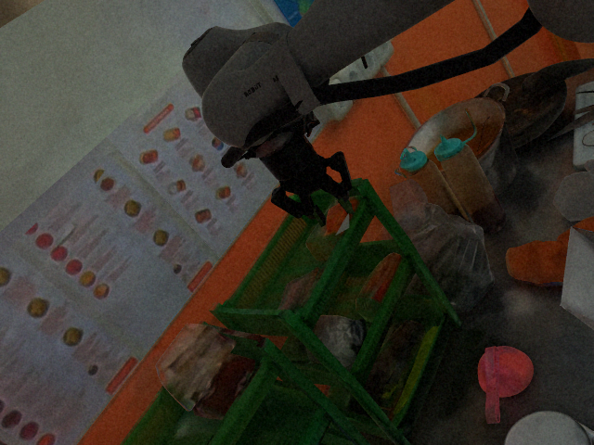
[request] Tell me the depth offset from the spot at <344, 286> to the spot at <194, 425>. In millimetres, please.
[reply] About -274 millimetres.
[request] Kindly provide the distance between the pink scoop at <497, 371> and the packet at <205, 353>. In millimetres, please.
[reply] About 469 millimetres.
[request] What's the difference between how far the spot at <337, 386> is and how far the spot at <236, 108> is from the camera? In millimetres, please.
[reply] About 261 millimetres.
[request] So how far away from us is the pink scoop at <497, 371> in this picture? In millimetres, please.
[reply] About 835 millimetres.
